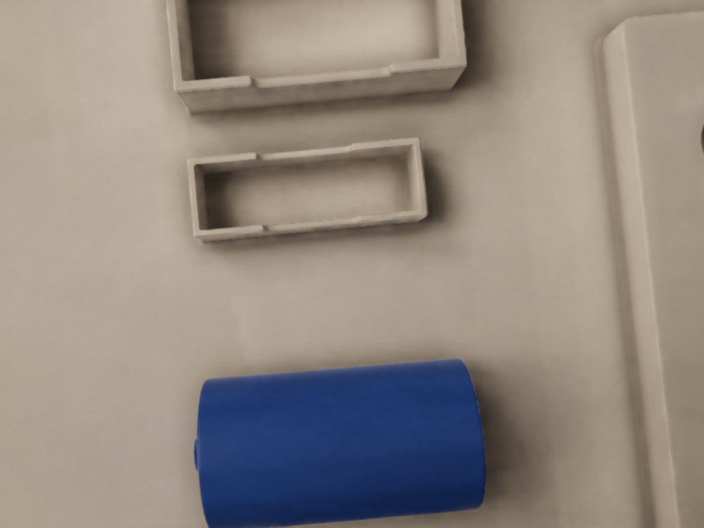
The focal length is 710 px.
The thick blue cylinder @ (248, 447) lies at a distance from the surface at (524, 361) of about 74 mm.
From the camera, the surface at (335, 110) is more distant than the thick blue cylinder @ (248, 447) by 37 mm.
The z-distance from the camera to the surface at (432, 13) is 179 mm.
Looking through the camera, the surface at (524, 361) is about 177 mm away.
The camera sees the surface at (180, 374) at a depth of 172 mm.
